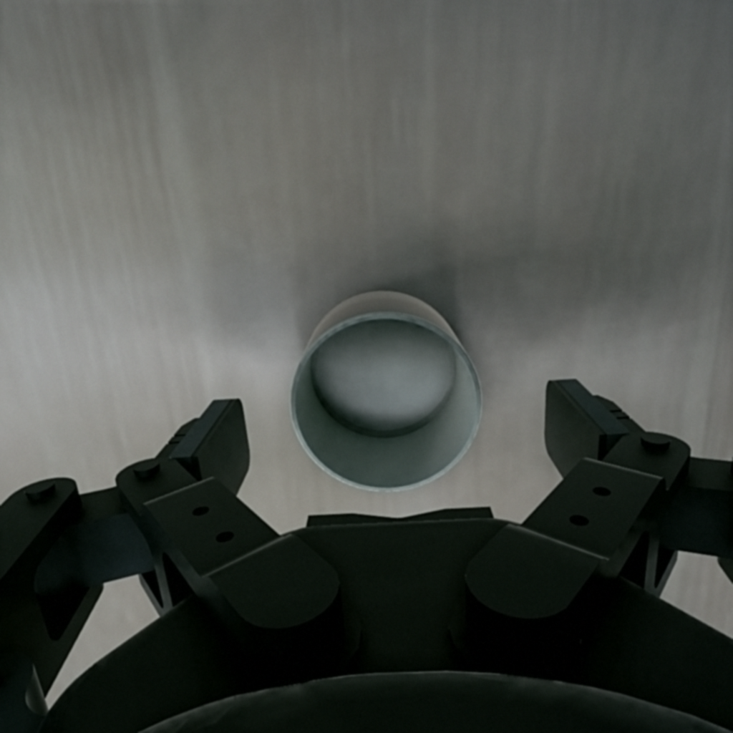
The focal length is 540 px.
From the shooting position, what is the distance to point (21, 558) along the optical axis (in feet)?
0.278

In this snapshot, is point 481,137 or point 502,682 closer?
point 502,682

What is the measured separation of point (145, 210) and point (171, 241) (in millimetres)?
13

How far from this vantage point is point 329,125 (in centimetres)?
17.8

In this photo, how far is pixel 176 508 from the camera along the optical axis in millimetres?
85

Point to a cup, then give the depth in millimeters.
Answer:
(371, 385), 201 millimeters

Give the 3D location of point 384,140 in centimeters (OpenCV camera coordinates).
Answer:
(0.6, -7.5, 17.9)

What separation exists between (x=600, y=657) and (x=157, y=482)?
0.261 feet

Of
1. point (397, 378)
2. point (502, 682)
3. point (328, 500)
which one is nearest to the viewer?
point (502, 682)

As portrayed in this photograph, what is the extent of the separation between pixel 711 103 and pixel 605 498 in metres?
0.159

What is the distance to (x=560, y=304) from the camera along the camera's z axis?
195 millimetres

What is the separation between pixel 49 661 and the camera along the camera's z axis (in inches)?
3.53

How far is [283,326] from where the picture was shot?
0.199 metres

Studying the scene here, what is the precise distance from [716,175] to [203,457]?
184 mm

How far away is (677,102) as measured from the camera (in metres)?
0.173

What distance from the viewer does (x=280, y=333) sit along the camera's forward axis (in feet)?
0.657

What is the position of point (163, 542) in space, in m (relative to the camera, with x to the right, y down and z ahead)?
(-0.031, 0.027, 0.082)
